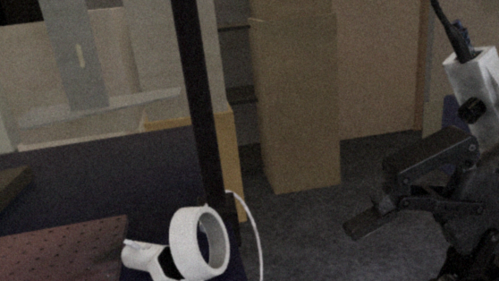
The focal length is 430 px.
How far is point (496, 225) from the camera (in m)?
0.315
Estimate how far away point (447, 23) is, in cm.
33.1
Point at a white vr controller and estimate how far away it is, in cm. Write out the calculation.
Pixel: (164, 261)
Edge pixels: (143, 270), (226, 228)
Span in the image = sqrt((226 - 143)**2 + (270 - 228)**2) = 93 px
Physical span ~ 11.1 cm
Distance from the camera = focal length * physical span / span in the image = 430 * 11.1 / 93 = 51.3 cm
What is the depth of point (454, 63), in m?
0.355
